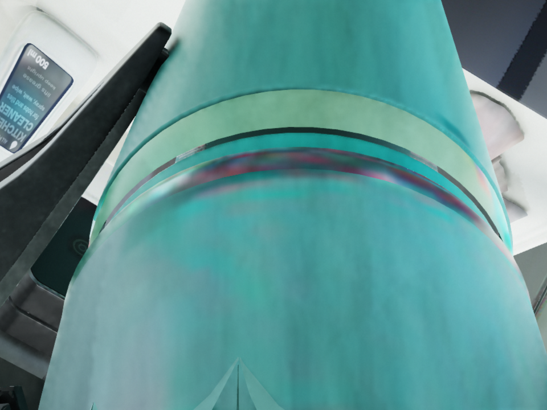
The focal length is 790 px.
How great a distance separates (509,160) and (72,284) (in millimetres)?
474

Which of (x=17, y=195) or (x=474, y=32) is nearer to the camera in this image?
(x=17, y=195)

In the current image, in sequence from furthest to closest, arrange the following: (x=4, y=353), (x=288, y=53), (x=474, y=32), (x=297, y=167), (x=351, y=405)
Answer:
(x=474, y=32), (x=4, y=353), (x=288, y=53), (x=297, y=167), (x=351, y=405)

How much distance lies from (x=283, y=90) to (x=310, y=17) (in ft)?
0.09

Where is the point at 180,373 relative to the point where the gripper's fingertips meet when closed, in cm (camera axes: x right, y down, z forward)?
(-1.2, -1.0, -2.6)

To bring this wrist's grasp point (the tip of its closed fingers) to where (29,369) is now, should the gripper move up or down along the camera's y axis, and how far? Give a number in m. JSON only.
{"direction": "down", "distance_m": 0.021}

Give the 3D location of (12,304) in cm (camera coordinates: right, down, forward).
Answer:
(-7.1, 2.7, 21.8)

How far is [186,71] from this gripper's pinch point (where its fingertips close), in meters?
0.06

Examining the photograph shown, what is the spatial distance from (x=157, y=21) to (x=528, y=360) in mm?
627

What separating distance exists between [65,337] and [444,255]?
0.142ft

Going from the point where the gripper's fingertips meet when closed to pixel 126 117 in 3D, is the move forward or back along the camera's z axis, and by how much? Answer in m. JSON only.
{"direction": "forward", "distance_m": 0.044}

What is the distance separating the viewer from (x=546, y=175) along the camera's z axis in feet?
1.72

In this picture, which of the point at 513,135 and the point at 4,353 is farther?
the point at 513,135

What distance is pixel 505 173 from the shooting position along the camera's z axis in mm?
556

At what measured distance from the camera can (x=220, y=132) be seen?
10.4cm

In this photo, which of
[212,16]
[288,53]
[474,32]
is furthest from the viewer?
[474,32]

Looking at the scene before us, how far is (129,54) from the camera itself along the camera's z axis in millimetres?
149

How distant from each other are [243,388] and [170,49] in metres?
0.10

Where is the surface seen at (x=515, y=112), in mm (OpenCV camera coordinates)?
(146, -56, 475)

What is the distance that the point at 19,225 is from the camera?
13.4cm

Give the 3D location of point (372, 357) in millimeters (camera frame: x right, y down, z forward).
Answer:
(9, 14, 70)

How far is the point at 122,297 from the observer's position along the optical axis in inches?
3.32

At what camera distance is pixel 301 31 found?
0.409 feet

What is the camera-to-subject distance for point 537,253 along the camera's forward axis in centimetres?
158.7

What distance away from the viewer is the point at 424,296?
0.08 m

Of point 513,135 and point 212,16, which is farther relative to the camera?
point 513,135
